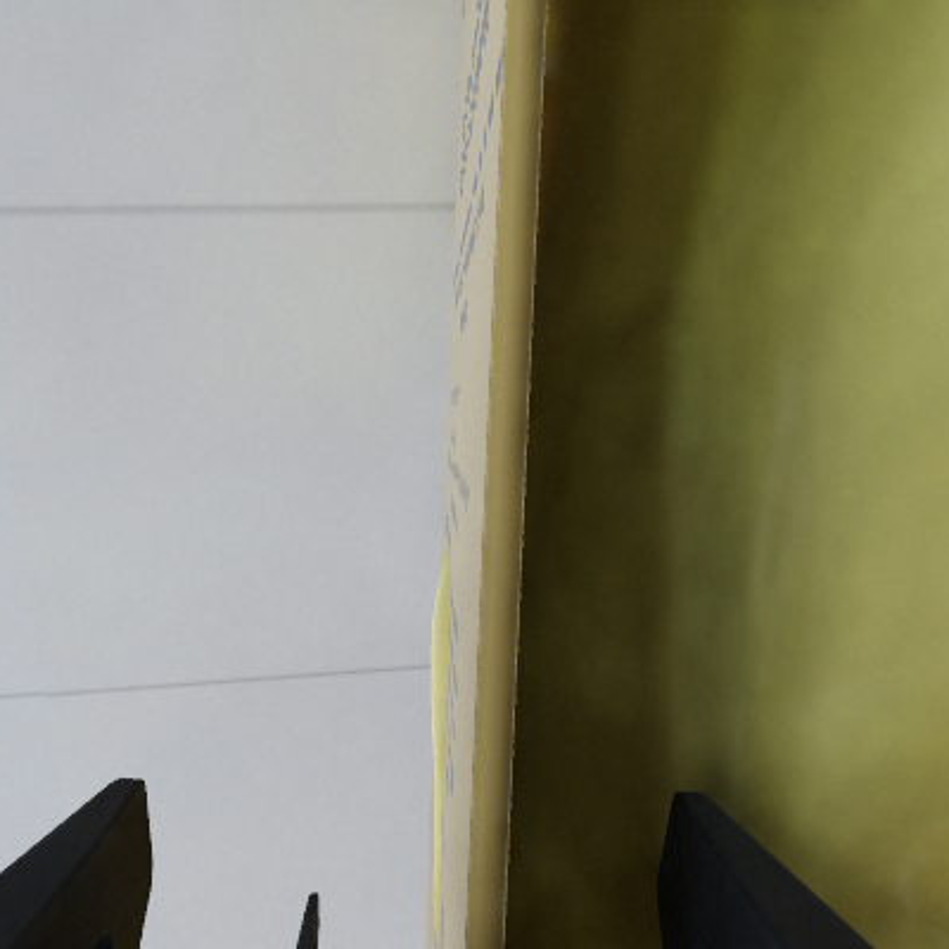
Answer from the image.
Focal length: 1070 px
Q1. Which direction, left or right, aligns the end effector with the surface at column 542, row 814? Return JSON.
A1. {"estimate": "right"}

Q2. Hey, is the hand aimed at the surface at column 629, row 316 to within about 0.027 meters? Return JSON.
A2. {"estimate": false}

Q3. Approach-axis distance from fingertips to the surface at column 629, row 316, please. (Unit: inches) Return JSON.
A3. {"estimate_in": 2.0}

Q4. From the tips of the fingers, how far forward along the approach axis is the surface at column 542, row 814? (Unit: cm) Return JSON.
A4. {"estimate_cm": 2.4}

